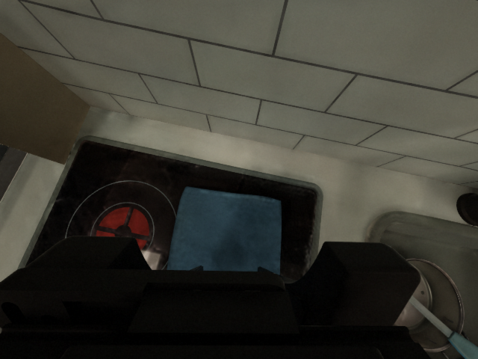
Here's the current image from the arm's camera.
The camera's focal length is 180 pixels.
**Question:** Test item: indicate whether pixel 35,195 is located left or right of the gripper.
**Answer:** Left

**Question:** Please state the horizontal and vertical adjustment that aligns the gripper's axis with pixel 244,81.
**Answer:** 1.2 cm to the right; 14.5 cm up

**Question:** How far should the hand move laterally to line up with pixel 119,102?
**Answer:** 11.7 cm to the left

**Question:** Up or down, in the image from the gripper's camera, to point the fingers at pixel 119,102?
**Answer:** Up

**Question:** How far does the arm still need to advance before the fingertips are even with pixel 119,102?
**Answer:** 9.7 cm

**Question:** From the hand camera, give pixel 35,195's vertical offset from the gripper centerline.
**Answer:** 4.3 cm up

